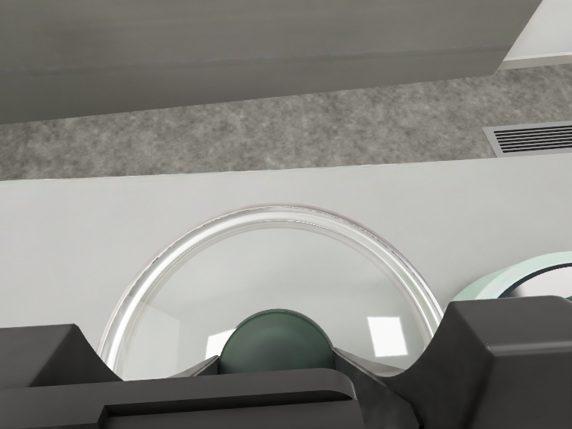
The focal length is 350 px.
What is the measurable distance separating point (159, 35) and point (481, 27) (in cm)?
108.9

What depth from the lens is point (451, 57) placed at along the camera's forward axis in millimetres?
1332

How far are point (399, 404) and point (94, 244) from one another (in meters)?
0.365

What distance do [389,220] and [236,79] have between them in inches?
42.65

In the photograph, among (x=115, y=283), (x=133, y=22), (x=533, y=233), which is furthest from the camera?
(x=133, y=22)

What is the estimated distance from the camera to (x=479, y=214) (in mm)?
381

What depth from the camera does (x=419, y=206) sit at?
1.259 feet

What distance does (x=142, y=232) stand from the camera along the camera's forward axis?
37.0 centimetres

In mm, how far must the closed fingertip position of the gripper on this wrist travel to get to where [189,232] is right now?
96

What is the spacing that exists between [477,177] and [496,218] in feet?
0.168

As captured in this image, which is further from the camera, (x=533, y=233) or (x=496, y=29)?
(x=496, y=29)

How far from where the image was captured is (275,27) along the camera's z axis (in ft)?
3.632

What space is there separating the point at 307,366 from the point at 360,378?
0.041 metres

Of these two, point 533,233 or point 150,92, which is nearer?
point 533,233

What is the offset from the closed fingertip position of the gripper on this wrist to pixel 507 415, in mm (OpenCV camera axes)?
(39, -35, -105)

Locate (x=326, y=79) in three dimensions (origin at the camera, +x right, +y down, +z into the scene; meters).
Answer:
(0.157, -0.523, 1.350)

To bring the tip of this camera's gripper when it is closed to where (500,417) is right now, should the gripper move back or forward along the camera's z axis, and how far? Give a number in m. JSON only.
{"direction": "back", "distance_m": 0.105}

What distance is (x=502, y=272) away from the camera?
0.958ft

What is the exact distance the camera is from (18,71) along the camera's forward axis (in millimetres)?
1134

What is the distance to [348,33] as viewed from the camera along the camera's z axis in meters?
1.168

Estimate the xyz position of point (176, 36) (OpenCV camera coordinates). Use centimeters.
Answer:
(-34.3, -55.7, 109.0)

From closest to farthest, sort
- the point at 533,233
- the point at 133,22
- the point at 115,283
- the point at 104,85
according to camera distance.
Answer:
the point at 115,283
the point at 533,233
the point at 133,22
the point at 104,85

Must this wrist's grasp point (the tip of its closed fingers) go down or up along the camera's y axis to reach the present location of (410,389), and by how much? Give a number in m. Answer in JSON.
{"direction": "up", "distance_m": 0.029}

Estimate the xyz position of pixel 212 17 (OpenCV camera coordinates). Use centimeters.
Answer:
(-22.0, -59.2, 104.8)

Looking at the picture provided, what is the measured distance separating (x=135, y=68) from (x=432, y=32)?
1.026 meters

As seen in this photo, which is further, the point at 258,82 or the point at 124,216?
the point at 258,82

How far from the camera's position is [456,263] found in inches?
14.17
